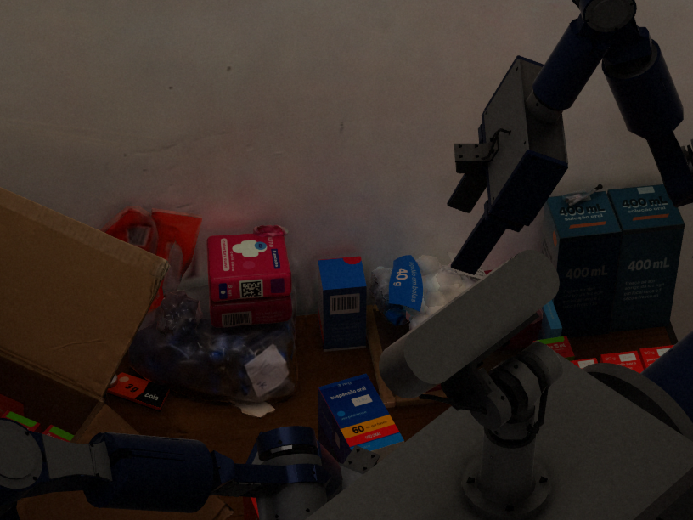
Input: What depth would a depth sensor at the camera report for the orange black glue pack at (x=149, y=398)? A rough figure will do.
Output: Roughly 8 ft
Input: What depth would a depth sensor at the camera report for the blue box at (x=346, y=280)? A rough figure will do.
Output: Roughly 8 ft
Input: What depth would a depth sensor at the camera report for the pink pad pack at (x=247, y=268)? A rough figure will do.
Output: Roughly 7 ft
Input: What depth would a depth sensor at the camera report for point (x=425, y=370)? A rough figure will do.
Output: Roughly 5 ft
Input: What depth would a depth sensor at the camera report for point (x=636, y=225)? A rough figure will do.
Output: Roughly 7 ft
